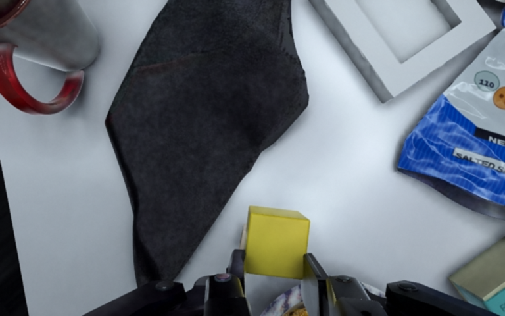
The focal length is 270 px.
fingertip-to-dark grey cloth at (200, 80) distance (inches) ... 7.2
